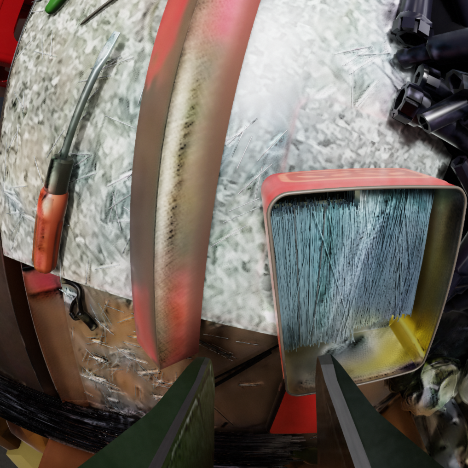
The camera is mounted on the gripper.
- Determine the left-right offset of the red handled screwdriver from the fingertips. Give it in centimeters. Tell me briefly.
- 14.5 cm left or so.
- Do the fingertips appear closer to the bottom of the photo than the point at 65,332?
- Yes.
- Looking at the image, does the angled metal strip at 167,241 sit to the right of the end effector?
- No
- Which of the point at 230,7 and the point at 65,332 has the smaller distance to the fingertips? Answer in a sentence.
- The point at 230,7 is closer.
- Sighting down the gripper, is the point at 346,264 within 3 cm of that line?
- No
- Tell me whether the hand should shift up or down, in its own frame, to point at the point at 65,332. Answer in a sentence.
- Move the gripper down.
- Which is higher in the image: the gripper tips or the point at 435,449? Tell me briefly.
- The gripper tips are higher in the image.
